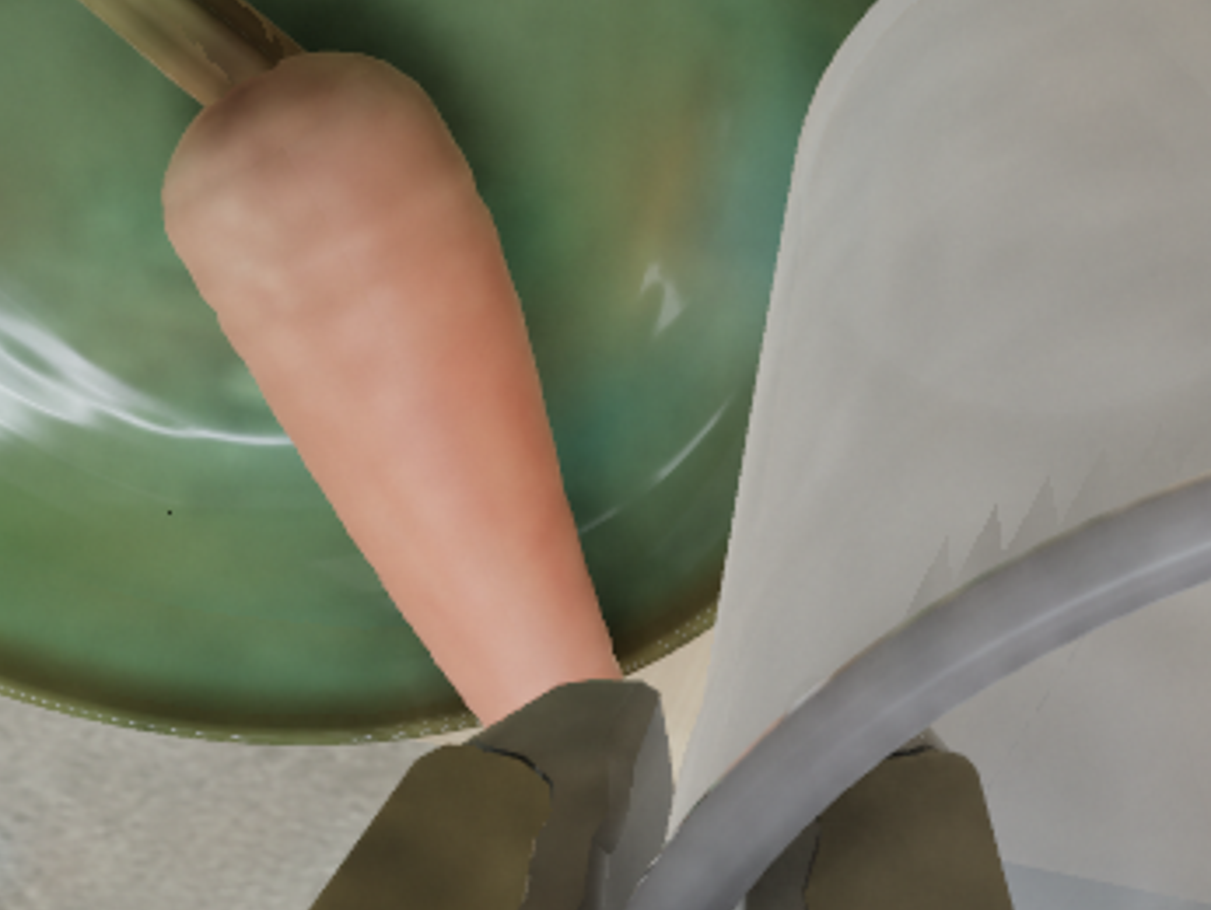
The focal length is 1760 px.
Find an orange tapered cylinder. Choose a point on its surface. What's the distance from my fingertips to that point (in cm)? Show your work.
Where the fingertips would meet: pixel (727, 754), depth ≈ 13.2 cm
Orange tapered cylinder: pixel (428, 435), depth ≈ 24.1 cm
Forward = object depth − fingertip depth = 24.1 − 13.2 = 10.9 cm
Right of the fingertips ≈ -5.0 cm
Down from the fingertips ≈ -3.1 cm
Total distance = √(forward² + right² + down²) = √(10.9² + (-5.0)² + (-3.1)²) = 12.4 cm
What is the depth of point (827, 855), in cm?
10.4
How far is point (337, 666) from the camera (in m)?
0.299
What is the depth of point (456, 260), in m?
0.238
